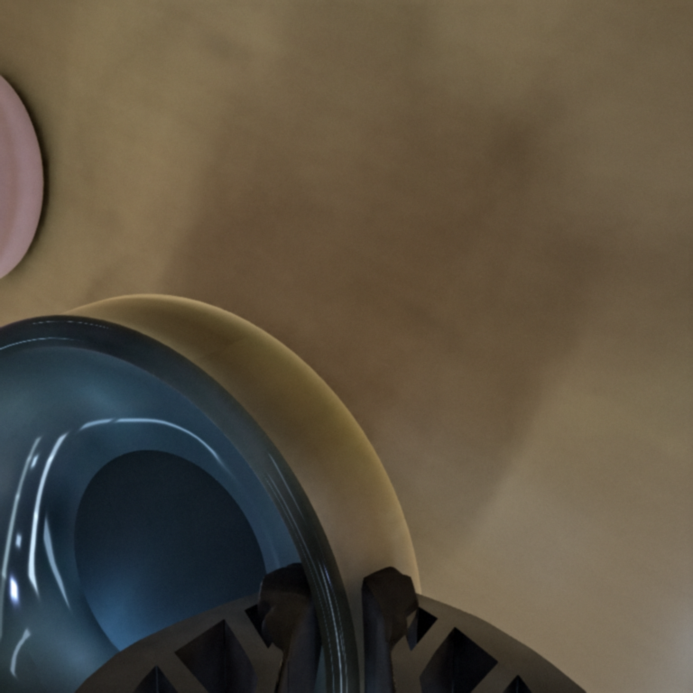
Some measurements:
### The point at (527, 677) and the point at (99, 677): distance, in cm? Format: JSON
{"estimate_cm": 4.0}

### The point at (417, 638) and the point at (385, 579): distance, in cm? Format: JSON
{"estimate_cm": 0.9}

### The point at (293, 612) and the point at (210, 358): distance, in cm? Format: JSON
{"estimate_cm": 3.8}

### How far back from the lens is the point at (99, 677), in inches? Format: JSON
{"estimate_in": 3.0}

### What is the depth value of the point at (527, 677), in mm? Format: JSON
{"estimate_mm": 78}

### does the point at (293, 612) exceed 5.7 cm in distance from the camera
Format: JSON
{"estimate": true}

